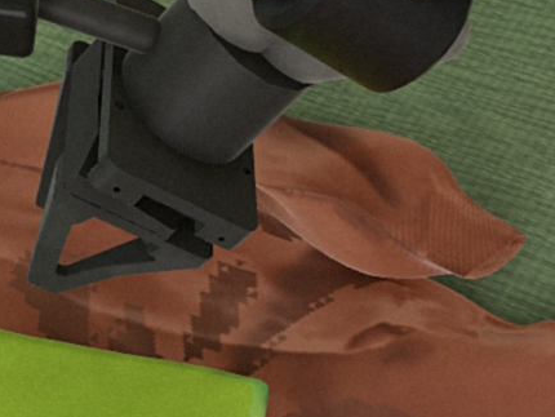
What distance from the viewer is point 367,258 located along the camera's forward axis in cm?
59.4

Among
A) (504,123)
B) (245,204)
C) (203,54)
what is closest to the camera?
(203,54)

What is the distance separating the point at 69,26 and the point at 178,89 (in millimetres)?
44

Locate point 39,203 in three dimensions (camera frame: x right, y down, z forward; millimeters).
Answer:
(-103, -2, 517)

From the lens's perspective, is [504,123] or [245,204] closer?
[245,204]

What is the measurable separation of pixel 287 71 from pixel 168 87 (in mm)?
42

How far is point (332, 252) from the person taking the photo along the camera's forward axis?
607mm

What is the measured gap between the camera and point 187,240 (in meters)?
0.452

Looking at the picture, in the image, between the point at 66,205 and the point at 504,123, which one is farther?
the point at 504,123

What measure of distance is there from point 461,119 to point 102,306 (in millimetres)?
229

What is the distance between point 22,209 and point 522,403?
0.989 feet

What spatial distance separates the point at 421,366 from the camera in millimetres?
575

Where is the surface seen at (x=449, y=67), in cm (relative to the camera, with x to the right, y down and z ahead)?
(10.3, -8.4, 70.5)

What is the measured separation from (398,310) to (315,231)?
0.057 m

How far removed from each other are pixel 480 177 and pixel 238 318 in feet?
0.518

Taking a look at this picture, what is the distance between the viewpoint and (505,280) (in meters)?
0.624

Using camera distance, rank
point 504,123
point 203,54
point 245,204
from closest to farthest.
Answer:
point 203,54 → point 245,204 → point 504,123

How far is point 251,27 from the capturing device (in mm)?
396

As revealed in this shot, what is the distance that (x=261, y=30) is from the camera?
1.308 ft

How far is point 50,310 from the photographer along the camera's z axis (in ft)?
2.116

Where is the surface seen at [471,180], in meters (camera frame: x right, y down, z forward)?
(0.108, -0.016, 0.658)

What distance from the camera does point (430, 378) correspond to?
0.574 metres
